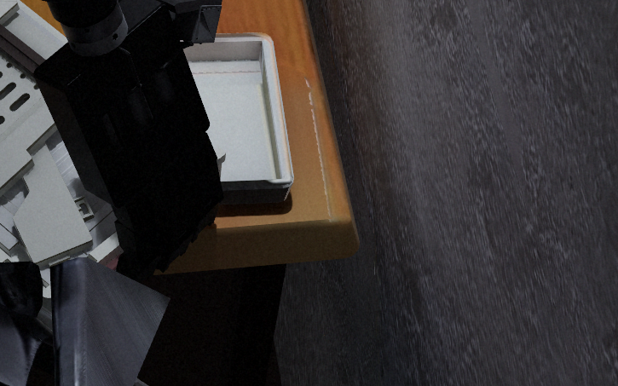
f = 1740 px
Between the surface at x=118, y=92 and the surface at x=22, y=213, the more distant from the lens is the surface at x=22, y=213.
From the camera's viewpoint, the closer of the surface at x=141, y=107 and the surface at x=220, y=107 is the surface at x=141, y=107.
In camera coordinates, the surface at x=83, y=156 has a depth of 1.32 m.
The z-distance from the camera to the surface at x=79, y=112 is 1.28 m.
